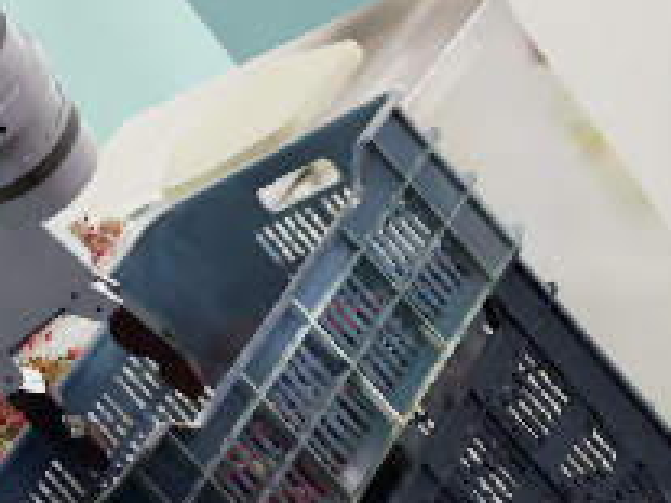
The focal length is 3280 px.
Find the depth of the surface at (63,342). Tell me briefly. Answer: 349 cm, roughly.
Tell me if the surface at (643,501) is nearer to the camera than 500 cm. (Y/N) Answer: Y
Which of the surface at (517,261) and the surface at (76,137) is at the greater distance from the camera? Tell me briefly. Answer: The surface at (517,261).
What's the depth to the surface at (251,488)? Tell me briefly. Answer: 269 cm from the camera.
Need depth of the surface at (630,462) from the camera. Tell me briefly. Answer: Its depth is about 301 cm.
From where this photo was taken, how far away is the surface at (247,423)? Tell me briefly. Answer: About 271 cm.
